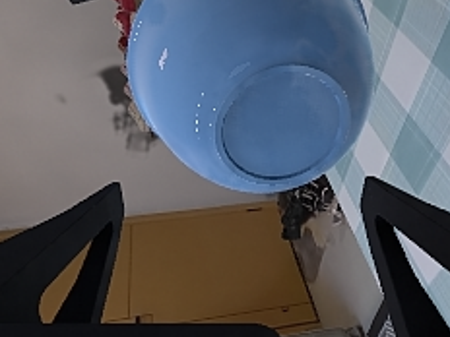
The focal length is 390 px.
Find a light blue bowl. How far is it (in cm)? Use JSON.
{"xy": [257, 47], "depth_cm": 18.6}
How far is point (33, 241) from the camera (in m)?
0.093
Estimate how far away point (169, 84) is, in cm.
20.8
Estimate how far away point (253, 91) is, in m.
0.192
